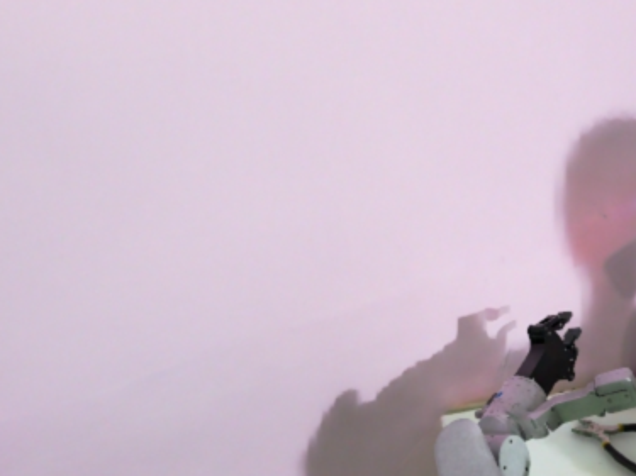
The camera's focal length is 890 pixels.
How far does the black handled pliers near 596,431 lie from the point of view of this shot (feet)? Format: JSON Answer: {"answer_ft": 4.3}
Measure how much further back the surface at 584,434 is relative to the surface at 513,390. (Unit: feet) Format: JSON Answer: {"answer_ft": 0.8}
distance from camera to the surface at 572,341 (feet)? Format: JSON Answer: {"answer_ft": 3.9}
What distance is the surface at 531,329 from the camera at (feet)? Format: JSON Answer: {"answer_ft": 3.8}
